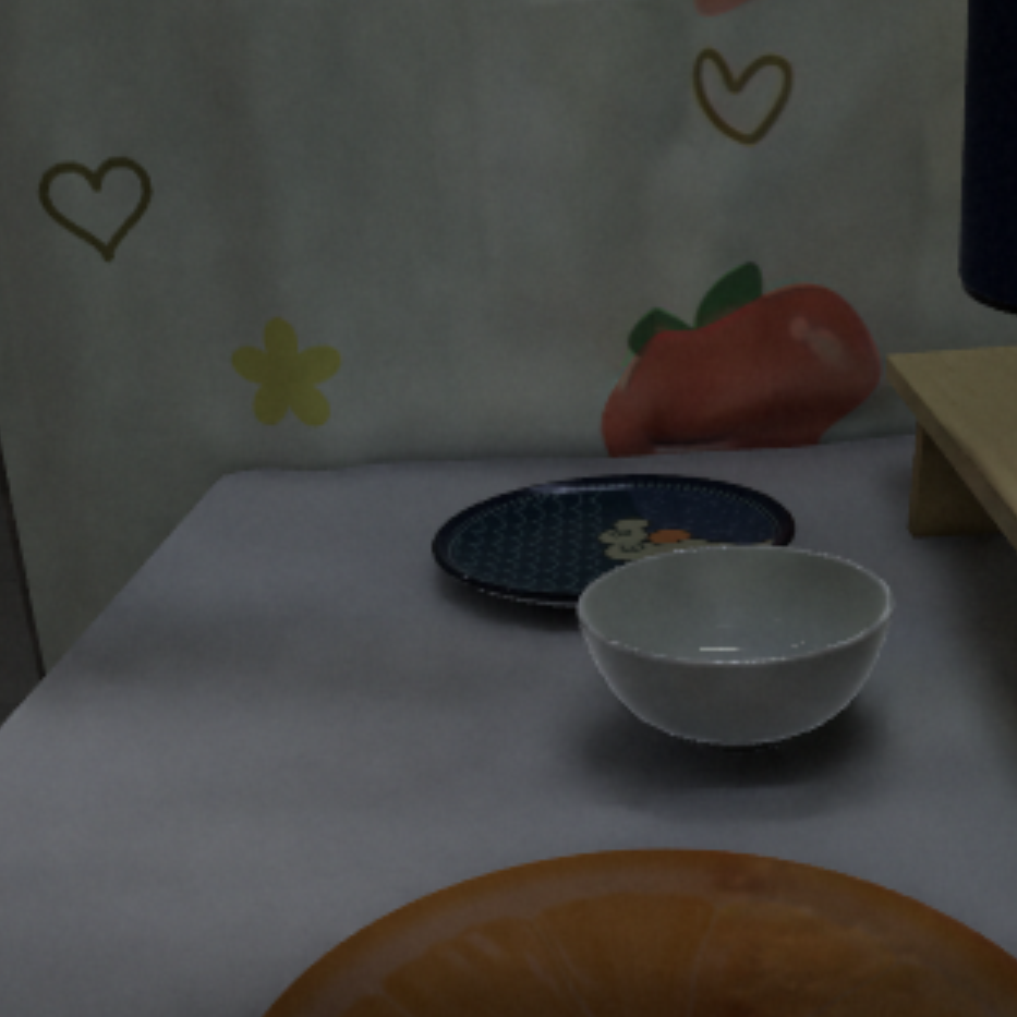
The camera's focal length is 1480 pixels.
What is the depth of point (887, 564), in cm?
67.8
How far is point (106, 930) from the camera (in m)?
0.452
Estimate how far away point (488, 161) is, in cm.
83.6
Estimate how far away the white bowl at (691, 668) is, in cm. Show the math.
True size ≈ 9.8 cm
Edge pixels: (588, 649), (879, 649)
Size in the image = 879 - 588 = 291 px
Depth = focal length · true size / size in the image = 1480 · 9.8 / 291 = 49.8 cm
